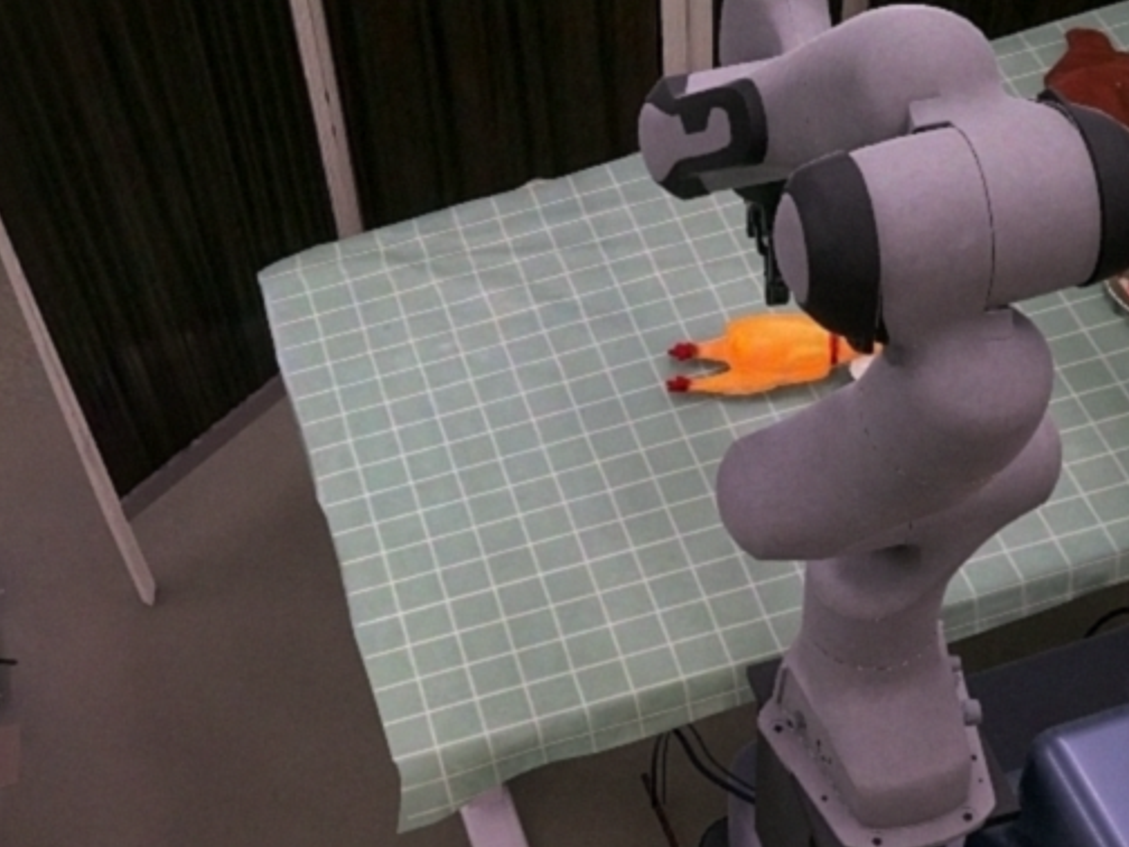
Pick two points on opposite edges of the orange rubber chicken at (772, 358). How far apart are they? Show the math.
Physical size ≈ 7.2 cm
Endpoints: (763, 316), (778, 385)
Size in pixels = √((778 - 763)² + (385 - 316)²) = 71 px
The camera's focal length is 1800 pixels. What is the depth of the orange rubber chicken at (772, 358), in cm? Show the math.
Distance = focal length × physical size / size in pixels = 1800 × 7.2 / 71 = 182.5 cm
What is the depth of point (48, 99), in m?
2.120
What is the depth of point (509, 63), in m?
2.326
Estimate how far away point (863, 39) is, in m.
1.108
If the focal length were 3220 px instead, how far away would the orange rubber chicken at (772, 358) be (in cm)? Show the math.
Distance = focal length × physical size / size in pixels = 3220 × 7.2 / 71 = 326.5 cm
